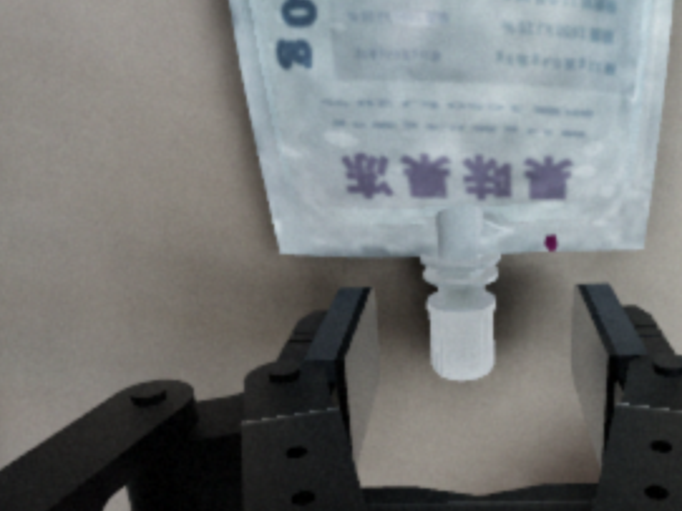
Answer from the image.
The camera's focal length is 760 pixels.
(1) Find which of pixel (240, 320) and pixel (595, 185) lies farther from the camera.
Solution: Measured from the camera, the farther of pixel (240, 320) and pixel (595, 185) is pixel (240, 320).
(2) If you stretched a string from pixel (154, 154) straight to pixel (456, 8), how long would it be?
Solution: Pixel (456, 8) lies at a distance from pixel (154, 154) of about 3.0 in.
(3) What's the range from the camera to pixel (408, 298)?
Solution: Pixel (408, 298) is at a depth of 6.8 in.
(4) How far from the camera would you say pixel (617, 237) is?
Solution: Measured from the camera, pixel (617, 237) is 6.2 in away.
